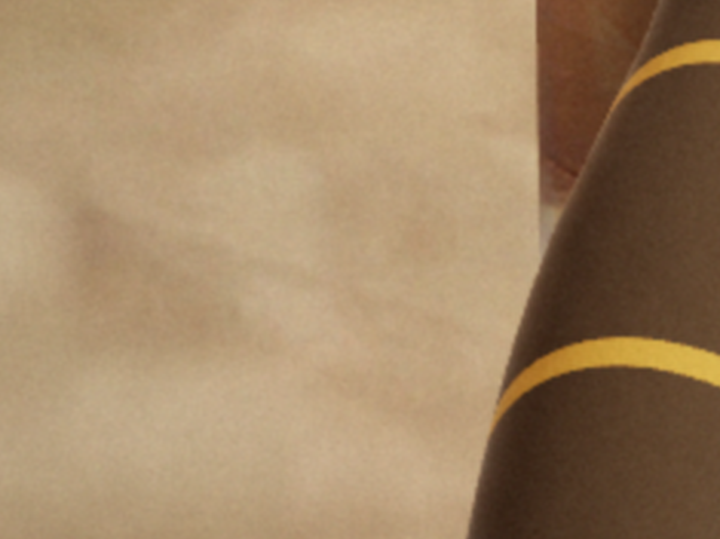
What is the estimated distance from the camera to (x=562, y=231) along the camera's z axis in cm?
48.6

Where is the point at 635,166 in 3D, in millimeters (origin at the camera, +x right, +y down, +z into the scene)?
(21, -8, 485)

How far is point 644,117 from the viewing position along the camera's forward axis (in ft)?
1.606

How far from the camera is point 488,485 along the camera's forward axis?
1.541ft

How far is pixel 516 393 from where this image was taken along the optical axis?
0.474m

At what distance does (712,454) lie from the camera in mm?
463

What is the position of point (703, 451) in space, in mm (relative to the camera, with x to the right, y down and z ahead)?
(25, 13, 463)

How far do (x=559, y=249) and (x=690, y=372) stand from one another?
0.021 metres

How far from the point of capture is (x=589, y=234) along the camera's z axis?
1.579 feet

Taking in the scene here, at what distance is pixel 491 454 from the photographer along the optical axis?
473 millimetres

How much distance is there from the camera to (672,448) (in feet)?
1.518

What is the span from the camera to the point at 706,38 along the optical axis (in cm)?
49.5

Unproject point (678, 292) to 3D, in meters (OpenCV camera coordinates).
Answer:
(0.023, 0.002, 0.473)
